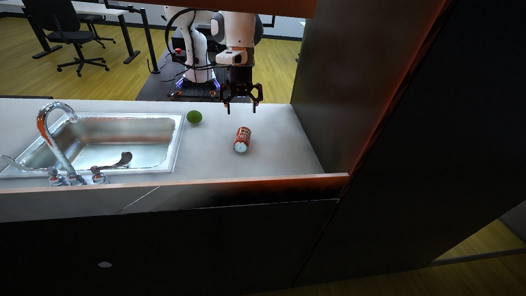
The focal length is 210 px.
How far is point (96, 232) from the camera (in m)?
0.580
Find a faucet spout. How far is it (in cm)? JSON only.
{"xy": [43, 111], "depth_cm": 46.4}
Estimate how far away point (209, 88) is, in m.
1.205
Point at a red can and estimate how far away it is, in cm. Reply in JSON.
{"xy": [241, 142], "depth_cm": 74.0}
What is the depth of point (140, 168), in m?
0.666
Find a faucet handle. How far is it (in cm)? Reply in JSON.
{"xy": [14, 163], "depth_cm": 53.1}
